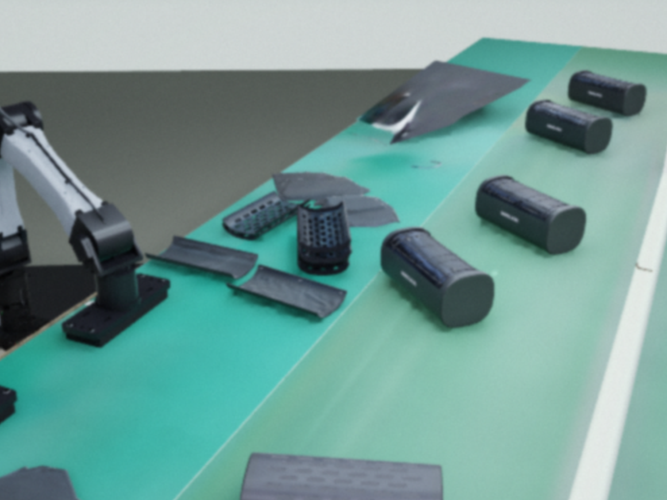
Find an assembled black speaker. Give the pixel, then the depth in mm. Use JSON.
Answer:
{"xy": [527, 203], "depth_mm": 1616}

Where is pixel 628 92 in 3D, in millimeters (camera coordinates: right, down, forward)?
(820, -437, 2418)

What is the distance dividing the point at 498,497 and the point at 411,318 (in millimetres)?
430

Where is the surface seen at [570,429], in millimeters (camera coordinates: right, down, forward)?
(306, 231, 1111)

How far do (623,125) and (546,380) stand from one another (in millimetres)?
1379

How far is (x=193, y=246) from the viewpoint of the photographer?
1583 millimetres

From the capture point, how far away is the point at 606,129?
214.0 cm

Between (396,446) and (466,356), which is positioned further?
(466,356)

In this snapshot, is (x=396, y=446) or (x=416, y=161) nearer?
(x=396, y=446)

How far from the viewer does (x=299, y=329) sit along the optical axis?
133.7cm

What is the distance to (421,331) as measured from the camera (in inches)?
52.57

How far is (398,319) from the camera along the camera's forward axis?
4.493 feet

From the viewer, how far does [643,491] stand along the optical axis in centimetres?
100.2

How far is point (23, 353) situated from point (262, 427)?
40.4 centimetres

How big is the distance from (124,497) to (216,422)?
0.171m

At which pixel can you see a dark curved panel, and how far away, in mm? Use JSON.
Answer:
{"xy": [309, 299], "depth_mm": 1417}

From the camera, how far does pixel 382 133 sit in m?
2.293

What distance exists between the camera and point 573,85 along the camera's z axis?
8.389ft

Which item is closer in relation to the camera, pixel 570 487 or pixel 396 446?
pixel 570 487
